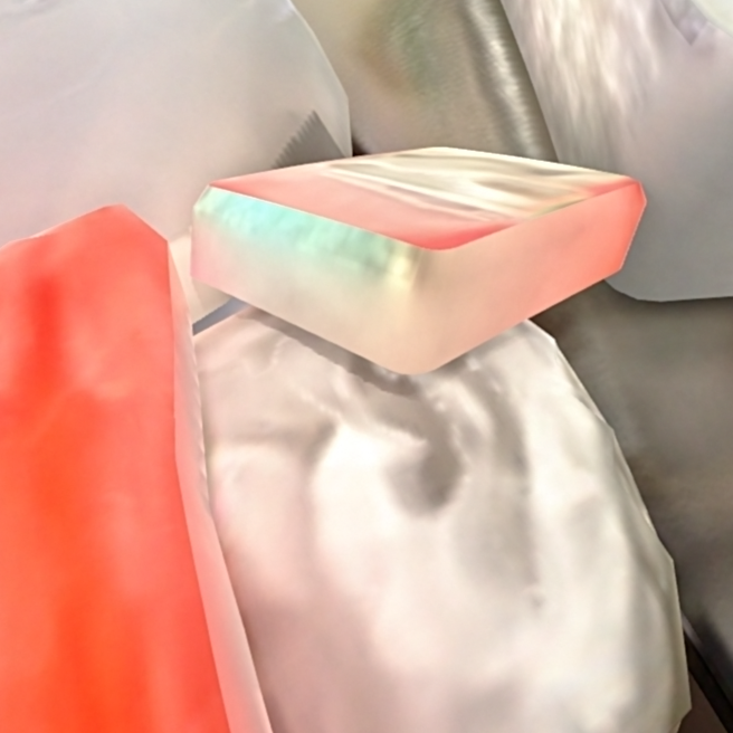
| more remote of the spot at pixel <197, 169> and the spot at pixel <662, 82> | the spot at pixel <197, 169> |
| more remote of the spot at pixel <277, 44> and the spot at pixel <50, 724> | the spot at pixel <277, 44> |
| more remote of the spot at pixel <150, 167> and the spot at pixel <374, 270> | the spot at pixel <150, 167> |
